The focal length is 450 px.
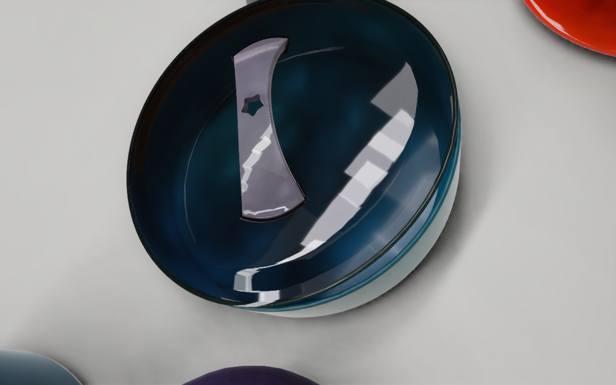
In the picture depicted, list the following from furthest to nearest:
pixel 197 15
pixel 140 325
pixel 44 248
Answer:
pixel 197 15 > pixel 44 248 > pixel 140 325

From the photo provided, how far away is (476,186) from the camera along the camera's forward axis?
147 mm

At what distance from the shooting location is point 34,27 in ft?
0.85

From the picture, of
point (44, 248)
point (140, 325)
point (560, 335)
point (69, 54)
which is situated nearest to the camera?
point (560, 335)

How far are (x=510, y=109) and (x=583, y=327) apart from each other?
7.2 cm

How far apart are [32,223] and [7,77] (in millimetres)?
100

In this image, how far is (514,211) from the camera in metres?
0.14

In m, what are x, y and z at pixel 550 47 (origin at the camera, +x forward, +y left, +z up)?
(0.156, -0.085, 0.051)

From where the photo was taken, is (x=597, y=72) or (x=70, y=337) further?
(x=70, y=337)

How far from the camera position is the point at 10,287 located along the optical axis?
196 millimetres

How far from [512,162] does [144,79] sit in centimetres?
16.7

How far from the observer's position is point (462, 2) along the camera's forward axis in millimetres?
174

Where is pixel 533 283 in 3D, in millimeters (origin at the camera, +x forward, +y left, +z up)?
(132, -67, -27)

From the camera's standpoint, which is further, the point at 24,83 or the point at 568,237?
the point at 24,83

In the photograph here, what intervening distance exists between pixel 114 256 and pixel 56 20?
6.14 inches

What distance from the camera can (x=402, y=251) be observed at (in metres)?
0.12

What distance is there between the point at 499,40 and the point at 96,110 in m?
0.18

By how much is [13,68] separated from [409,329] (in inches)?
9.99

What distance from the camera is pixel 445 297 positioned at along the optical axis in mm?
139

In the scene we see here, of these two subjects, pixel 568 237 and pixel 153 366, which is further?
pixel 153 366

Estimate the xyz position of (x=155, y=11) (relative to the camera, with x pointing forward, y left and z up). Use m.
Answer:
(0.230, 0.079, 0.093)

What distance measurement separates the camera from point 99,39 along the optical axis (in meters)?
0.24

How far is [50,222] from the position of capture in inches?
7.96
